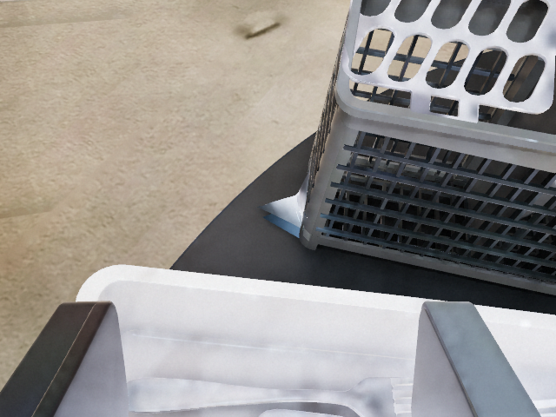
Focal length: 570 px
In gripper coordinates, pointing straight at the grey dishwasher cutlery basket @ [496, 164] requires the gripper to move down.
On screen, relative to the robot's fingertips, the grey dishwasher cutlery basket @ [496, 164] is higher.
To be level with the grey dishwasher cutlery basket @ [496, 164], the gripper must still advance 0.229 meters.
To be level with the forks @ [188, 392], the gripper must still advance 0.155 meters.
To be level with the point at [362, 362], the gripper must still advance 0.179 meters.
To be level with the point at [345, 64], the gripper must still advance 0.166 meters.
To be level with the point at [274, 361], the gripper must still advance 0.175 meters.
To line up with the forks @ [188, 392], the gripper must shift left.
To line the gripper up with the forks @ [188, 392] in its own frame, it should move 0.042 meters left and 0.129 meters down.
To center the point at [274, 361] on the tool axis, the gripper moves 0.001 meters left and 0.126 meters down.
